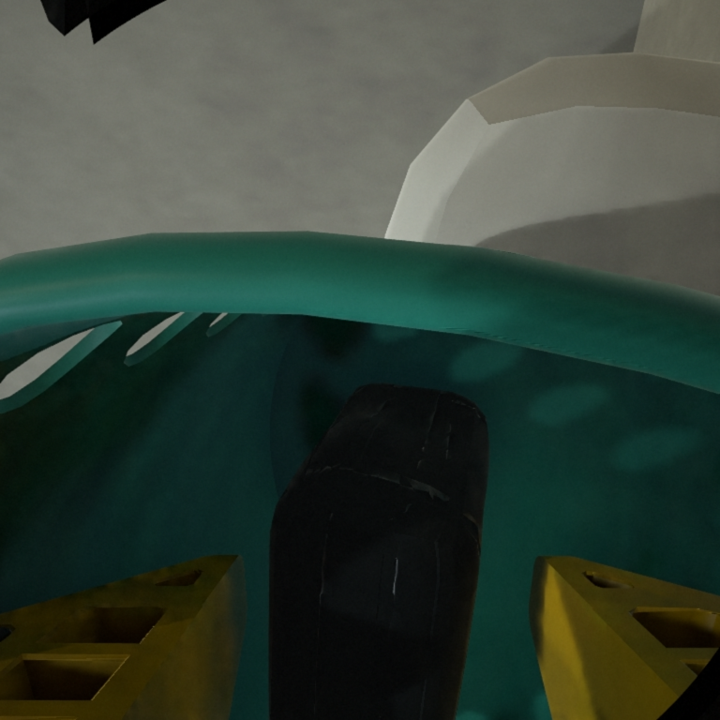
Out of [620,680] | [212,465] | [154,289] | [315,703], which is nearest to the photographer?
[154,289]

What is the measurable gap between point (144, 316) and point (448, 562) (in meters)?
0.049

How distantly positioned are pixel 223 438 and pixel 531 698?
0.105 meters

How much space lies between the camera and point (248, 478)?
0.146m

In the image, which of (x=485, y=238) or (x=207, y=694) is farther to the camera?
(x=485, y=238)

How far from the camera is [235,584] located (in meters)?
0.094

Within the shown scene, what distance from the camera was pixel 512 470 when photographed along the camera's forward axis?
0.140 m

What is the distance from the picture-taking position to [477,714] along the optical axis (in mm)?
163

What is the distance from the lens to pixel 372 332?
0.452ft

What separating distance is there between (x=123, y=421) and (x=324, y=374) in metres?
0.059

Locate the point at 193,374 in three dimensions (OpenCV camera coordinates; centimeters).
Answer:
(-2.9, 0.3, 10.6)

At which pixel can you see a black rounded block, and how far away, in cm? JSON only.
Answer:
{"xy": [334, 621], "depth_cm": 8.5}

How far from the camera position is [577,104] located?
0.447ft

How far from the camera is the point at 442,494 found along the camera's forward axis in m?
0.088

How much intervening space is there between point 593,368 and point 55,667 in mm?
109

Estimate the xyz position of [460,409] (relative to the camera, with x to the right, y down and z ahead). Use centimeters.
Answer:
(2.0, 1.0, 12.3)

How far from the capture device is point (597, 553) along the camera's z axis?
0.465ft

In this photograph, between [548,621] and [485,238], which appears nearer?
[548,621]
